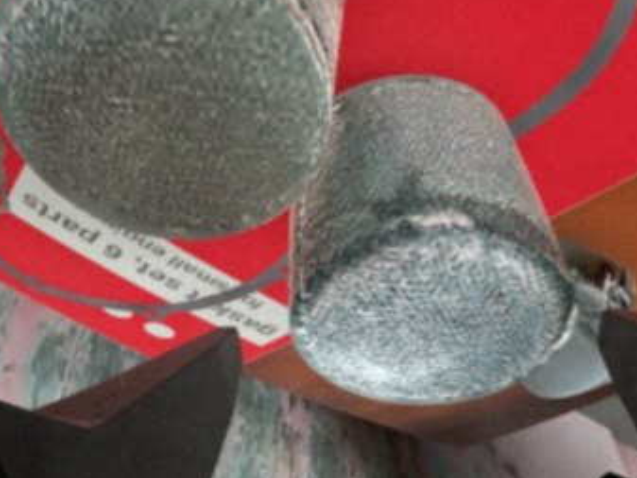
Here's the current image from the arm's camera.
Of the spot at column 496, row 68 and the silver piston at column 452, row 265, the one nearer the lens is the silver piston at column 452, row 265.
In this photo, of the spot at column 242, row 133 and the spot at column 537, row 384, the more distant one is the spot at column 537, row 384.
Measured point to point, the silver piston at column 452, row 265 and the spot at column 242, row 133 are 4.2 centimeters apart.
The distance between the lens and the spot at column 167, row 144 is 6.7 centimeters.
